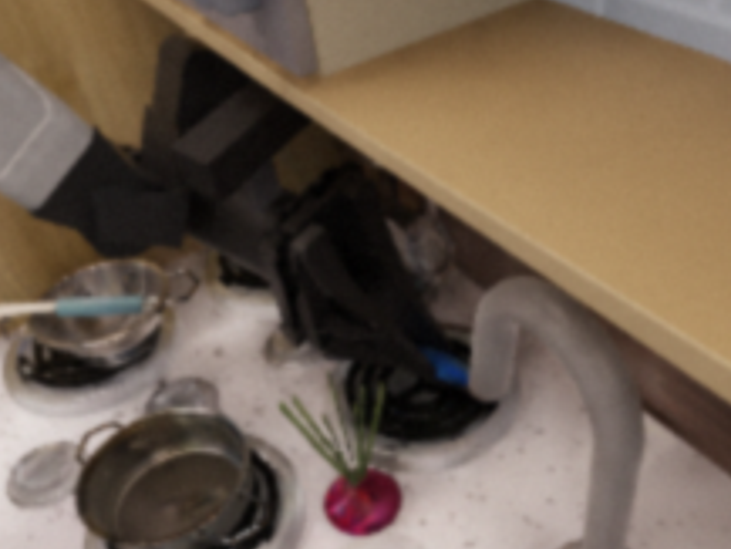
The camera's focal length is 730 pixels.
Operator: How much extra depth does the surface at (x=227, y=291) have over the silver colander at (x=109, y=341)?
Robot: 10 centimeters
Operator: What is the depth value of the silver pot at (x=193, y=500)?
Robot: 43 centimeters
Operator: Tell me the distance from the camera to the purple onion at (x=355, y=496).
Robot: 41 centimeters
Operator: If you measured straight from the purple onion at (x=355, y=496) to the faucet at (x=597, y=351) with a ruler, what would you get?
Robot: 22 centimeters
